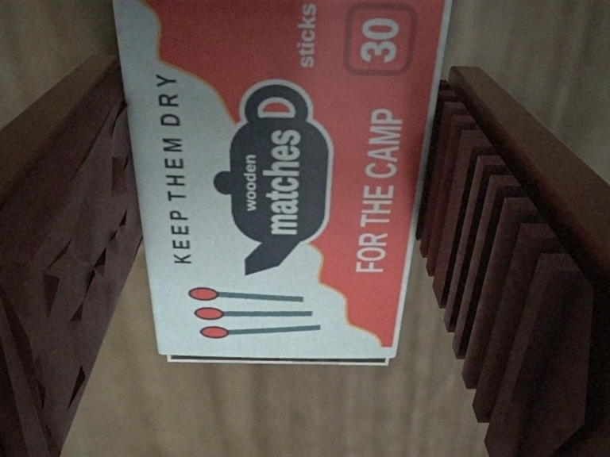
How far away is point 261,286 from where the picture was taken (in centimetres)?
8.0

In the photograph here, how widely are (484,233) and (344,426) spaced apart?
0.334ft

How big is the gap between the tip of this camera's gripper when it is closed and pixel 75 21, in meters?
0.04

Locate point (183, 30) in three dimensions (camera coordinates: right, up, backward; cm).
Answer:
(-1.3, 2.1, -6.2)

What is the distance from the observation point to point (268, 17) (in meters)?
0.06

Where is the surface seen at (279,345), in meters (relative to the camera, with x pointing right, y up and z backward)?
(-0.004, -0.017, -0.086)

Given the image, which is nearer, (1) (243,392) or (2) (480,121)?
(2) (480,121)

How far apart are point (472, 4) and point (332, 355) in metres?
0.06

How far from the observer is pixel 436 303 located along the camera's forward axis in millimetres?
124

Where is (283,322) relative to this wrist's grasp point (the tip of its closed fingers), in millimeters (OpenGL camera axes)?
(0, -24, -4)

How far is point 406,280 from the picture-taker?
80mm

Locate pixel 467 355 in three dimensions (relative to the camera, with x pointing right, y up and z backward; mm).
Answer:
(16, -12, -57)

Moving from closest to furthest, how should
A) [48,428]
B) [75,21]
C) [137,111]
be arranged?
[48,428]
[137,111]
[75,21]

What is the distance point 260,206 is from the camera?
0.07 m

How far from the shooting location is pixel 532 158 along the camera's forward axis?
0.170 ft

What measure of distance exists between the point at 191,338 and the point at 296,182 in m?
0.03

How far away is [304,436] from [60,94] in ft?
0.35

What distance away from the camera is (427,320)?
0.13 m

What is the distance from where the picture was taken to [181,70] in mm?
64

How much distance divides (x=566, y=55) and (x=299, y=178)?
5.7 cm

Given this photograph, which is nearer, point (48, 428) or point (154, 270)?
point (48, 428)

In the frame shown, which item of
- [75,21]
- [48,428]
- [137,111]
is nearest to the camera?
[48,428]

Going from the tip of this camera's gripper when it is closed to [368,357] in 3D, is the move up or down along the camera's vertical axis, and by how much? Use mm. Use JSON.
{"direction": "down", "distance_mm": 30}

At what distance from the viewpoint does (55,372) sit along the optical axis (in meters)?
0.05

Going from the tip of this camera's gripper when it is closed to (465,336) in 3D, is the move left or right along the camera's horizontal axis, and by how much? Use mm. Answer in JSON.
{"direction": "right", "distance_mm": 18}

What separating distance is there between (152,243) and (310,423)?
82mm

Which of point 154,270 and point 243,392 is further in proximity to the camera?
point 243,392
